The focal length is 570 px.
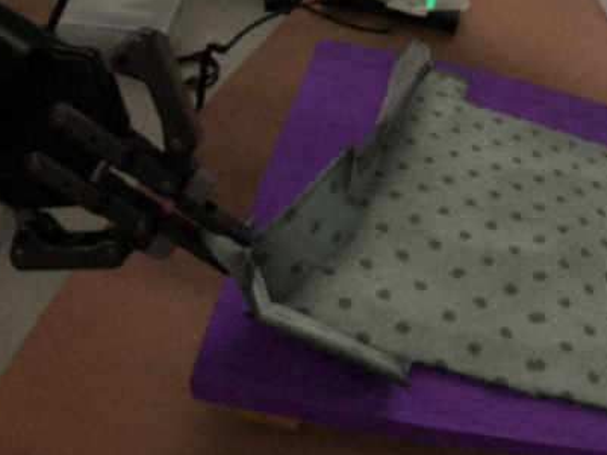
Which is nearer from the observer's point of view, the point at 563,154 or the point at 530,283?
the point at 530,283

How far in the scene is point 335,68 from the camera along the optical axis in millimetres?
532

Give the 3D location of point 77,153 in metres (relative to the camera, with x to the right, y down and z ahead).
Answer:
(-0.101, -0.035, 0.241)

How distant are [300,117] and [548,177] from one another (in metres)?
0.21

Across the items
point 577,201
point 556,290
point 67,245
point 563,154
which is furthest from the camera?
point 563,154

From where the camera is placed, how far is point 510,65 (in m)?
0.75

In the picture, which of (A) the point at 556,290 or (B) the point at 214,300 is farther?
(B) the point at 214,300

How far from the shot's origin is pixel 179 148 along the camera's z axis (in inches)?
9.48

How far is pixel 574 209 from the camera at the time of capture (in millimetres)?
407

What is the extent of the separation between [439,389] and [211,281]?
0.21m

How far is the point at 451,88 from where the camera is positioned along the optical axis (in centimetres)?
51.8

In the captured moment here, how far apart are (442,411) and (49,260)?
21.3 centimetres

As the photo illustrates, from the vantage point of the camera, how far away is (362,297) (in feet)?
1.07

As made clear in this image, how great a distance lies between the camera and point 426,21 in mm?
782

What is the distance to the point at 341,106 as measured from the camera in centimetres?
48.3

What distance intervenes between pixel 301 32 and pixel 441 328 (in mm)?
554

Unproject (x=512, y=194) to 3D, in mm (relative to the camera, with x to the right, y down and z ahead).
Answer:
(157, -28, 411)
